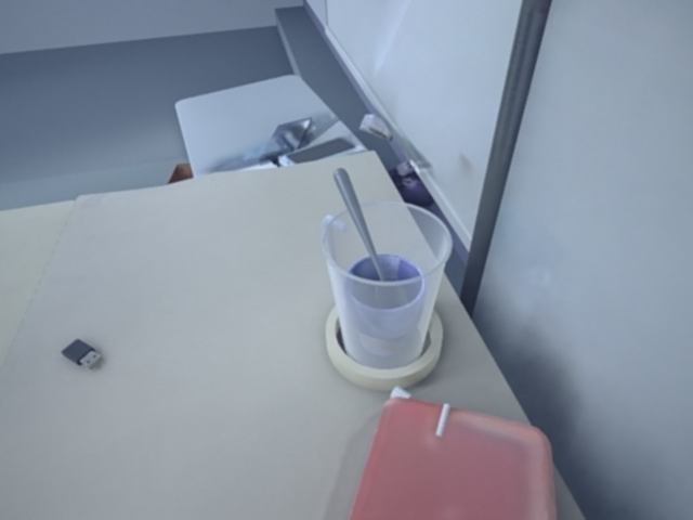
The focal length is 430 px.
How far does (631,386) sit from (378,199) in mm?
320

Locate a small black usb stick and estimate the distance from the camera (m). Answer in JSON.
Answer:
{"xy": [81, 349], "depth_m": 0.371}

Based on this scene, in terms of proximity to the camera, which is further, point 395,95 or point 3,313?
point 395,95

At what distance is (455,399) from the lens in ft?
1.082

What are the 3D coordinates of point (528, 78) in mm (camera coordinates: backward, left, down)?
(-348, -148, -147)

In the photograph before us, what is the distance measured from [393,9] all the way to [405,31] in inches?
4.00

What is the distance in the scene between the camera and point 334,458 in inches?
11.83

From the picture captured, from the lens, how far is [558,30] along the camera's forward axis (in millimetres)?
313

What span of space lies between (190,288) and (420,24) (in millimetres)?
772

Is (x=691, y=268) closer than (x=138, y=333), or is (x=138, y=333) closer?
(x=691, y=268)

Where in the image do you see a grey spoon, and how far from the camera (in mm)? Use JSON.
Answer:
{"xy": [345, 185], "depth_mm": 312}

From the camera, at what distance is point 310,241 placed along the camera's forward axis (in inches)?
18.79

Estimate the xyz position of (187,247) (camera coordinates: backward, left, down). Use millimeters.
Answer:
(-478, 176, -14)

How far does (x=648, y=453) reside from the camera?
318 millimetres

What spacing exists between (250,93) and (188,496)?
1483mm

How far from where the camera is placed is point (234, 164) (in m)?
1.174

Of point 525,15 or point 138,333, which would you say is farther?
point 138,333

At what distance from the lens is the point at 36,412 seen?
0.336 meters

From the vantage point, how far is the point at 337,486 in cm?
28.7
